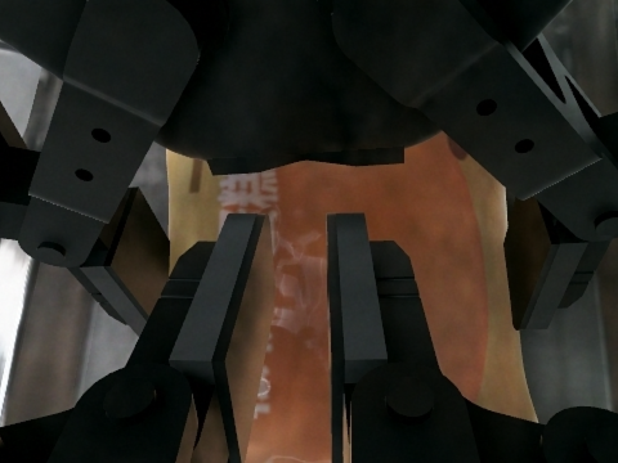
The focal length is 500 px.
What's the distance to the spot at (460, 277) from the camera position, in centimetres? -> Around 11.5 cm
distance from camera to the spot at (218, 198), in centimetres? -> Around 12.5 cm
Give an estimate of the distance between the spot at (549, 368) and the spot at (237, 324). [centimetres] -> Around 10.3 cm
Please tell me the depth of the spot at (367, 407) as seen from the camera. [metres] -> Around 0.052 m
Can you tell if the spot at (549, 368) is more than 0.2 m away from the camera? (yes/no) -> No
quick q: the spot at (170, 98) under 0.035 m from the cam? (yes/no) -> No
